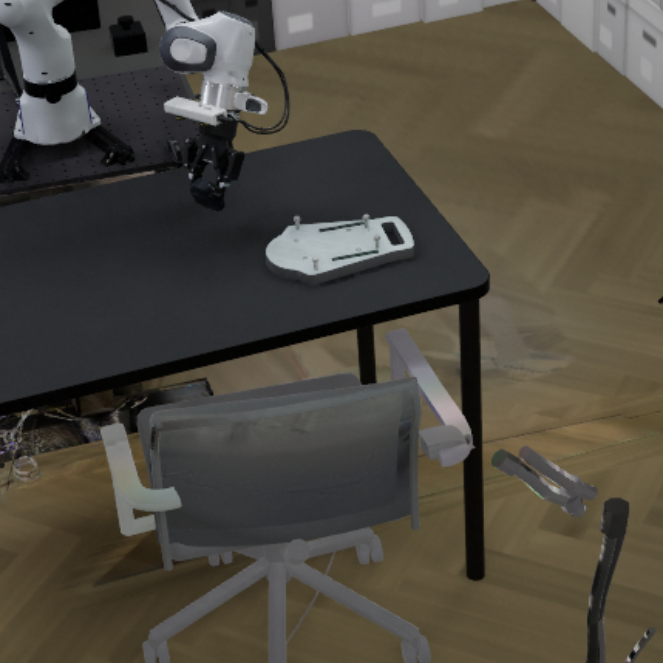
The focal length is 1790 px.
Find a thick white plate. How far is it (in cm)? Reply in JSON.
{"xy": [325, 257], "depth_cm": 337.7}
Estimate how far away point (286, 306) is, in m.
3.286
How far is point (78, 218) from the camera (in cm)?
361.8
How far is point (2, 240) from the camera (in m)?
3.569
